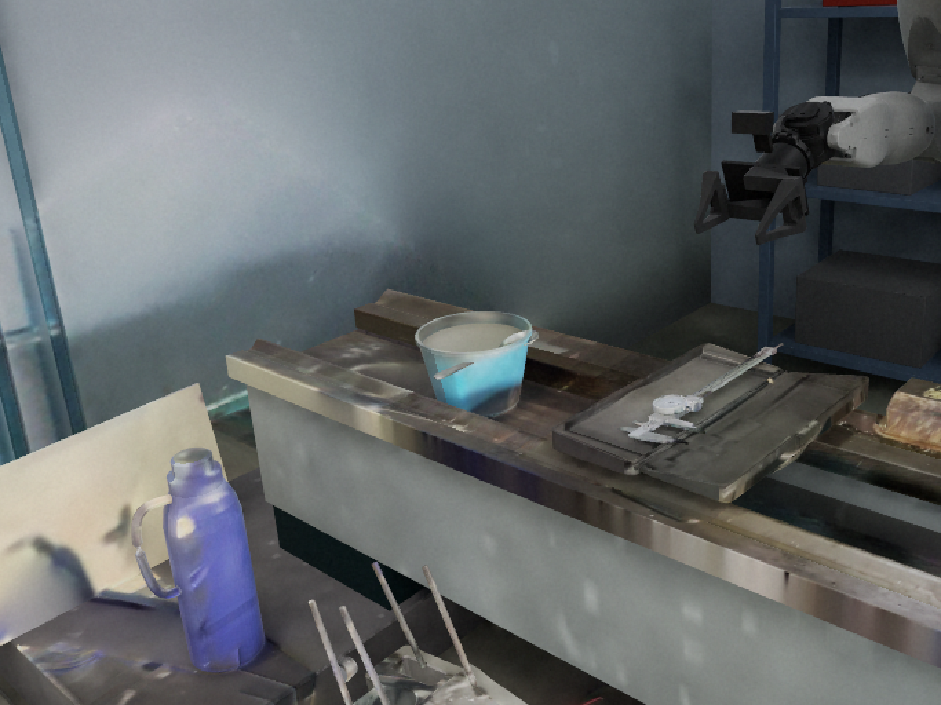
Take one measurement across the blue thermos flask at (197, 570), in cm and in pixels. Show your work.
Actual size ≈ 12.9 cm
Edges: (146, 582), (250, 559)
Apparent size = sqrt((250 - 146)^2 + (582 - 559)^2) = 107 px
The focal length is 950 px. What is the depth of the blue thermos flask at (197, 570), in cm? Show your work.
Depth = focal length * actual size / apparent size = 950 * 12.9 / 107 = 114.5 cm
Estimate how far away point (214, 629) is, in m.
1.236
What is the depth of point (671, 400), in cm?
109.1
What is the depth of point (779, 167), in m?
1.103
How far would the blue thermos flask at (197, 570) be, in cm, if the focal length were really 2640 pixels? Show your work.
Depth = focal length * actual size / apparent size = 2640 * 12.9 / 107 = 318.3 cm
